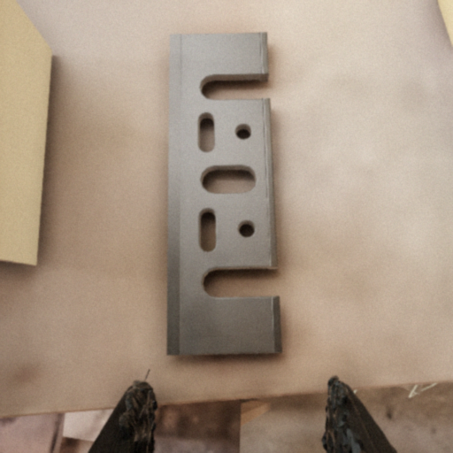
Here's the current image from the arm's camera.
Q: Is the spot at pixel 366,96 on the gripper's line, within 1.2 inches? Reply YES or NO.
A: NO.
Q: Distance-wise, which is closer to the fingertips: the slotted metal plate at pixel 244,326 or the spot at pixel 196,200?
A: The slotted metal plate at pixel 244,326.
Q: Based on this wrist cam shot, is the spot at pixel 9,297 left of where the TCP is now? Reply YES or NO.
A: YES.
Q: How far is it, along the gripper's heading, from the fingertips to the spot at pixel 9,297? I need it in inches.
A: ~0.9 inches.
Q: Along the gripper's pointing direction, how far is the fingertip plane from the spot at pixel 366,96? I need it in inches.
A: ~2.7 inches.
